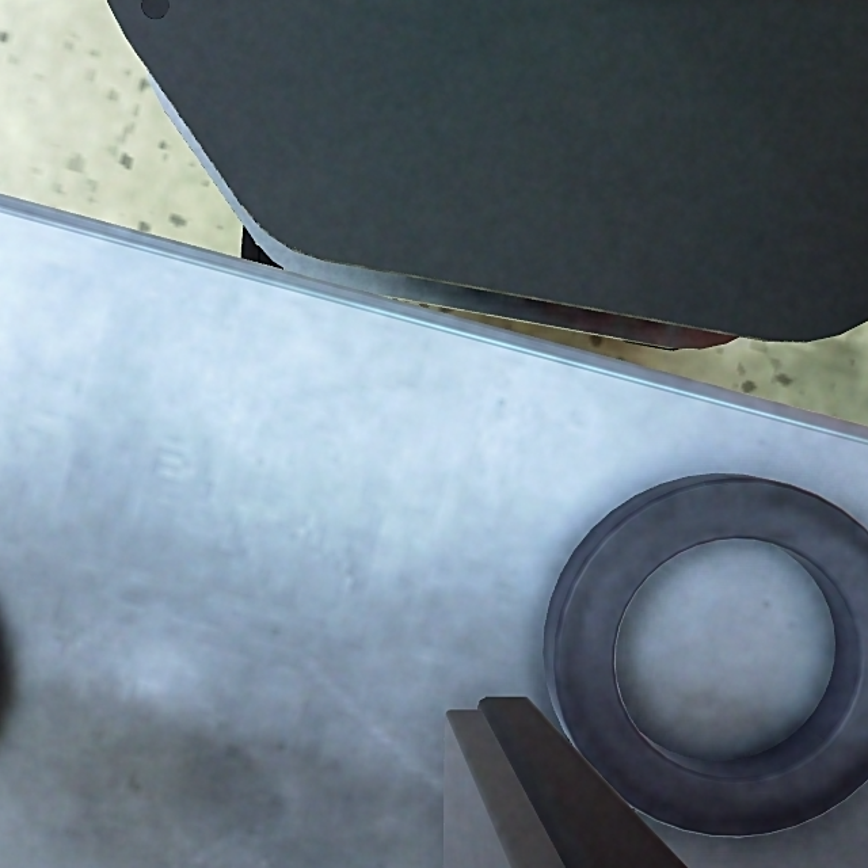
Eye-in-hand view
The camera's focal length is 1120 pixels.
What lateral offset separates point (726, 658) from the gripper's fingertips? Use a full sentence.
Answer:
The left/right displacement of point (726, 658) relative to the tool tip is 6.7 cm to the right.
Teleop check — nudging the hand 7 cm forward, would it still be short of point (726, 658)? Reply YES or NO.
Answer:
NO
How far above or below the gripper's pointing line does point (726, 658) sit in the in-hand camera? Use a full sentence.
Answer:
In the tool frame, the up-or-down offset from the tool line to point (726, 658) is 0.4 cm up.
